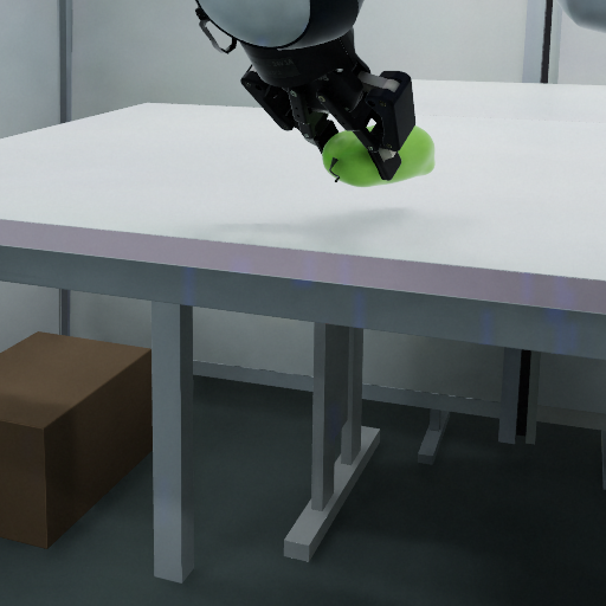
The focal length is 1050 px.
What's the range from the camera to pixel (x=336, y=85)? I need it in cm. No need to be exact. Write numbers in words.
=> Seventy-four centimetres
How far does the camera sit from pixel (x=126, y=600)? I need it in cm. No need to be exact. Write numbers in words.
=> One hundred sixty-nine centimetres
Tell me the distance from the viewpoint to pixel (x=547, y=530). I need it in cm. No need to be exact. Write numbers in words.
=> One hundred ninety-eight centimetres
For this image, determine the depth of pixel (x=240, y=416). I need it in cm. No need to be exact. Write numbers in words.
=> Two hundred thirty-eight centimetres
